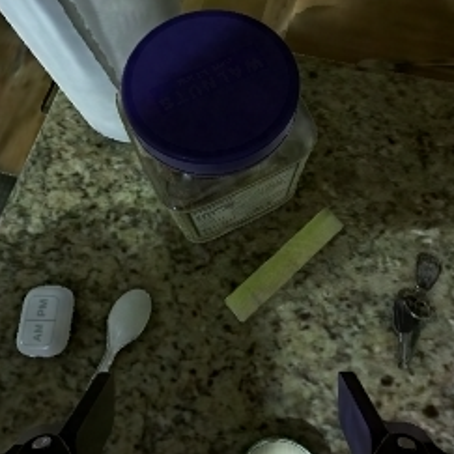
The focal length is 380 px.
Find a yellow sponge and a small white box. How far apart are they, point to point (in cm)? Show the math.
Yellow sponge: pixel (296, 258), depth ≈ 30.5 cm
Small white box: pixel (38, 314), depth ≈ 33.8 cm
Difference in the image plane ≈ 23.2 cm
Depth difference = 33.8 - 30.5 = 3.3 cm
Distance = √(difference in the image plane² + depth difference²) = √(23.2² + 3.3²) = 23.4 cm
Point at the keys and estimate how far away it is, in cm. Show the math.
Pixel: (417, 318)
Edge pixels: (409, 360), (421, 252)
Apparent size = √((421 - 409)² + (360 - 252)²) = 109 px
Actual size ≈ 9.9 cm
Distance from the camera = focal length · actual size / apparent size = 380 · 9.9 / 109 = 34.5 cm
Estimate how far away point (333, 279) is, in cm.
36.4
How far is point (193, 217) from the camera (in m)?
0.282
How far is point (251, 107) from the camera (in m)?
0.231
